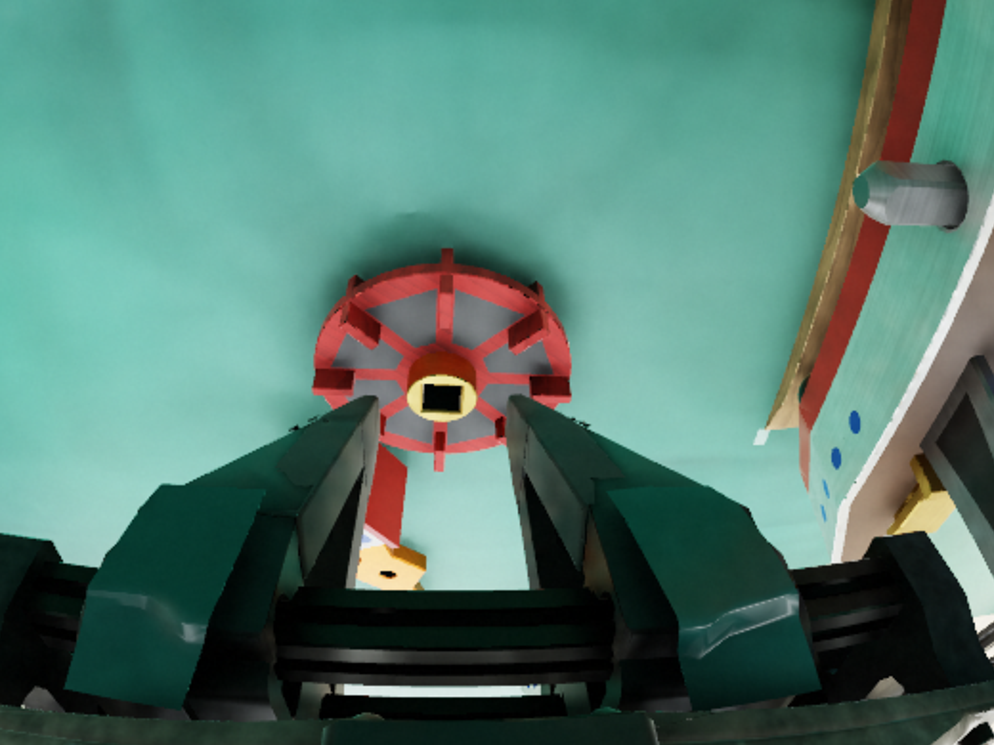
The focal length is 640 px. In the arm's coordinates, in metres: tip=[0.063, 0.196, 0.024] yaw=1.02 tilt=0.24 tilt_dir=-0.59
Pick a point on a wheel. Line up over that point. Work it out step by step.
Wheel: pixel (499, 335)
Going straight down, the gripper lands at: (444, 336)
Gap right in the image ~ 0.014 m
Gap up in the image ~ 0.012 m
Image right, in the arm's axes = (cos(yaw), sin(yaw)) = (cos(1.02), sin(1.02)) = (0.523, 0.852)
Image up, in the arm's axes = (-sin(yaw), cos(yaw)) = (-0.852, 0.523)
Move = gap right * image right + gap up * image up = 0.014 * (0.523, 0.852) + 0.012 * (-0.852, 0.523) = (-0.003, 0.018) m
New position = tip + move = (0.063, 0.196) + (-0.003, 0.018) = (0.060, 0.214) m
Distance to move = sqrt((-0.003)**2 + 0.018**2) = 0.018 m
Lined up to begin with (within 0.02 m)? 0.018 < 0.02, so yes
